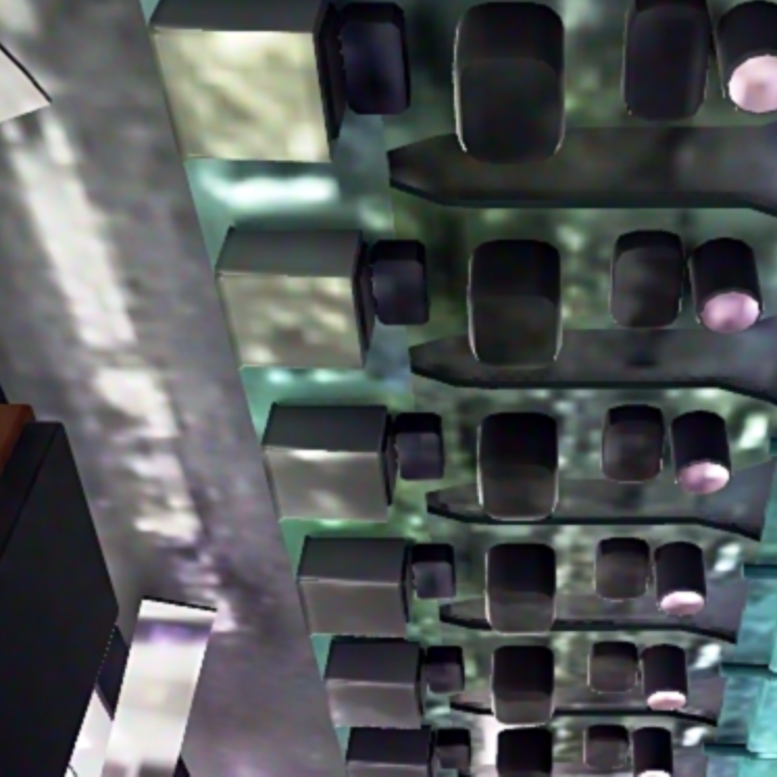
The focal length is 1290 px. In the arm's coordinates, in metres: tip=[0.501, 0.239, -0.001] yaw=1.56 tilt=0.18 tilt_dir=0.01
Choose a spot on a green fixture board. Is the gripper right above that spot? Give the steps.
Green fixture board: at (238, 53)
Spot straight below the gripper: (487, 344)
Gap right in the image ≈ -0.020 m
Gap up in the image ≈ 0.036 m
Image right, in the arm's axes = (cos(yaw), sin(yaw)) = (cos(1.56), sin(1.56)) = (0.011, 1.000)
Image up, in the arm's axes = (-sin(yaw), cos(yaw)) = (-1.000, 0.011)
Move = gap right × image right + gap up × image up = -0.020 × (0.011, 1.000) + 0.036 × (-1.000, 0.011) = (-0.036, -0.020) m
New position = tip + move = (0.501, 0.239) + (-0.036, -0.020) = (0.465, 0.219) m
Length of the move = √((-0.036)² + (-0.020)²) = 0.041 m
Lined up (within 0.02 m)? 0.041 ≥ 0.02, so no
